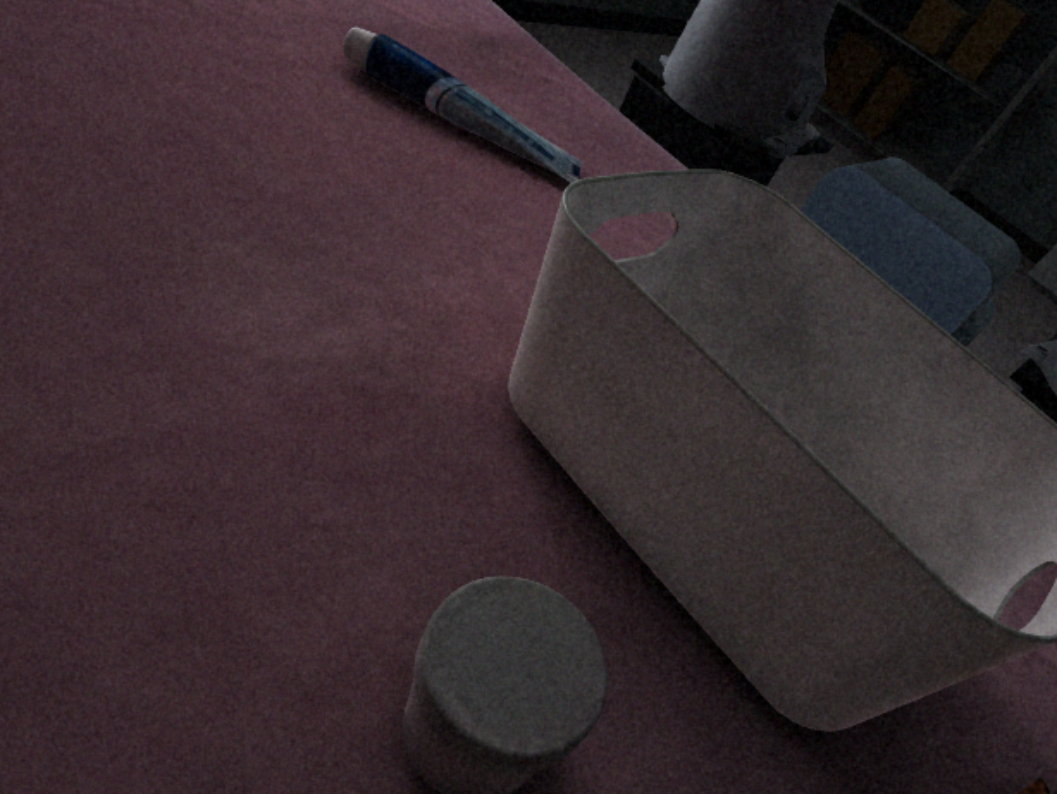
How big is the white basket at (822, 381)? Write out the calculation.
Real size ≈ 21.2 cm
Edge pixels: (545, 255), (1023, 656)
Size in the image = √((1023 − 545)² + (656 − 255)²) = 624 px
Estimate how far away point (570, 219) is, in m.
0.270
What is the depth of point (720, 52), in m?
0.711
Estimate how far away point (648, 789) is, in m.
0.251
